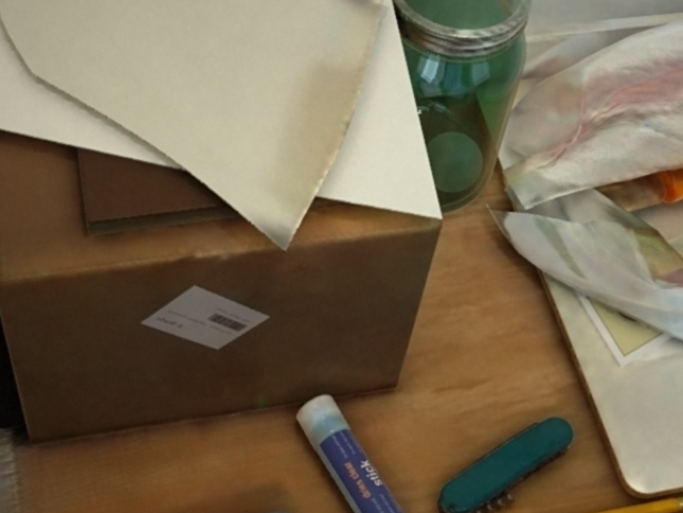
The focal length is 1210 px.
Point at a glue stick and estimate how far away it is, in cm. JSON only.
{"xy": [340, 450], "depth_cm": 66.5}
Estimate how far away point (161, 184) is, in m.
0.563
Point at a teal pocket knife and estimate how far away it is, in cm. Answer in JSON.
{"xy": [518, 461], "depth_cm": 68.2}
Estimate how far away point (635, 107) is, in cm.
79.2
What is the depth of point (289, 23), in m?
0.634
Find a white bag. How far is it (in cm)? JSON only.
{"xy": [609, 105], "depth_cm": 78.9}
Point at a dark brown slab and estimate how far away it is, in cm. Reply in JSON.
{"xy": [111, 207], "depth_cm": 55.1}
